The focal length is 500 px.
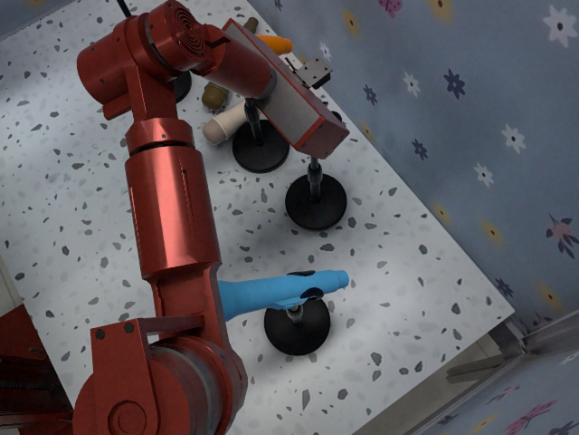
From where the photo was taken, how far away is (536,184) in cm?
60.5

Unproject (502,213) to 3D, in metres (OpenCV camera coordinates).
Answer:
(0.304, -0.006, 0.706)

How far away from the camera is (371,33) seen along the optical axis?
2.421ft

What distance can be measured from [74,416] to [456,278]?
0.72 meters

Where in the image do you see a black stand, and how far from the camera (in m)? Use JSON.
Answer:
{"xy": [318, 197], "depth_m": 0.871}

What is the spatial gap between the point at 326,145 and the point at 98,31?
2.679ft

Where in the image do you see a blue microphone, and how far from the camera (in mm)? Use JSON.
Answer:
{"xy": [292, 286], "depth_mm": 576}

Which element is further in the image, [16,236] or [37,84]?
[37,84]

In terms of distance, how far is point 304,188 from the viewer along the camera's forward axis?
2.968ft

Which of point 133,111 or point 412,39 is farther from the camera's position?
point 412,39

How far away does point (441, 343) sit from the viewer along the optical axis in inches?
32.27

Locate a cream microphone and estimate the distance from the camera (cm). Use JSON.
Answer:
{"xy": [217, 128], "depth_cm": 94.1}

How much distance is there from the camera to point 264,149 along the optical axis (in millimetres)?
947

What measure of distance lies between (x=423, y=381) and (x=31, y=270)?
1.13m

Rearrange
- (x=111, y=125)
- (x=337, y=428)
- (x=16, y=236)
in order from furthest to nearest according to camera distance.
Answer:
(x=111, y=125) → (x=16, y=236) → (x=337, y=428)

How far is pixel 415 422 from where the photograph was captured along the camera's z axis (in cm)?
145.6

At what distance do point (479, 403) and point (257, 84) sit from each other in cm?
59.9

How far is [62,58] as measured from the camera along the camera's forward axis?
1086 millimetres

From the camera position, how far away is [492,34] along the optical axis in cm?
52.9

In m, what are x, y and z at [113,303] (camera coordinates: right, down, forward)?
(-0.315, 0.153, 0.886)
